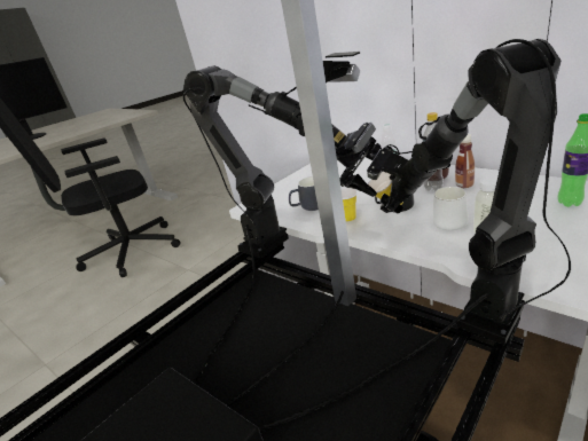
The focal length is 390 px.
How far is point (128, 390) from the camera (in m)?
0.71
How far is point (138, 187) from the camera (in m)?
2.32
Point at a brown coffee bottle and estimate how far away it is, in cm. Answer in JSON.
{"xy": [464, 178], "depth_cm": 121.4}
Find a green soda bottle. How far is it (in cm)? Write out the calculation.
Position in the image: (582, 136)
Endpoints: (567, 207), (586, 113)
Size in the image = √((586 − 567)² + (207 − 113)²) = 96 px
Real size ≈ 24.5 cm
Distance from the camera = focal length × real size ÷ size in the image = 390 × 24.5 ÷ 96 = 99.5 cm
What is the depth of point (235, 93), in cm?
87.7
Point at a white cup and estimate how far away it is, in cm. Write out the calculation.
Position in the image: (452, 202)
Endpoints: (433, 208), (467, 208)
Size in the image = 467 − 433 = 34 px
Real size ≈ 8.6 cm
Distance from the camera = focal length × real size ÷ size in the image = 390 × 8.6 ÷ 34 = 98.6 cm
